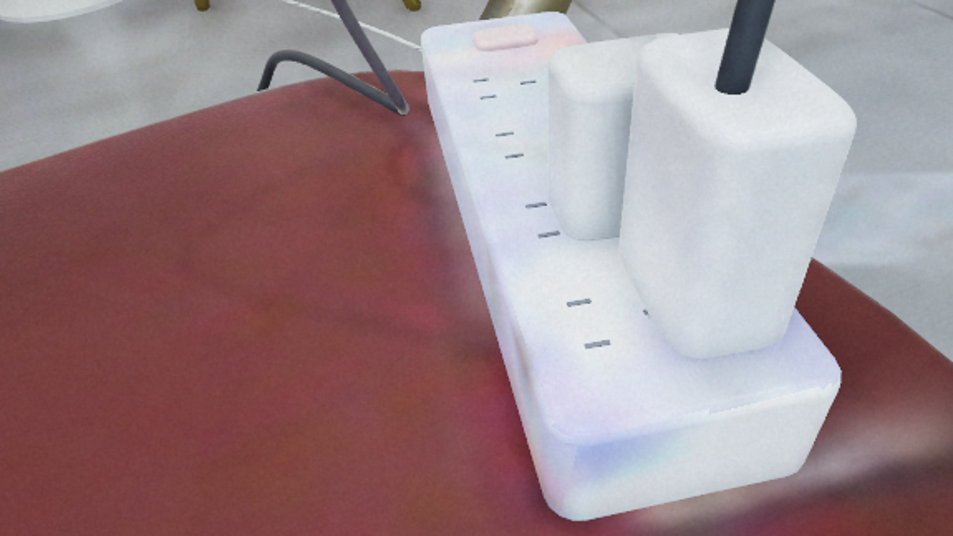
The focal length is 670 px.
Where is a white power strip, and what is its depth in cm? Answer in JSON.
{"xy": [619, 394], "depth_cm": 11.9}
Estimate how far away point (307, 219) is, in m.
0.21
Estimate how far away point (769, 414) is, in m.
0.12
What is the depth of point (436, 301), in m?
0.18
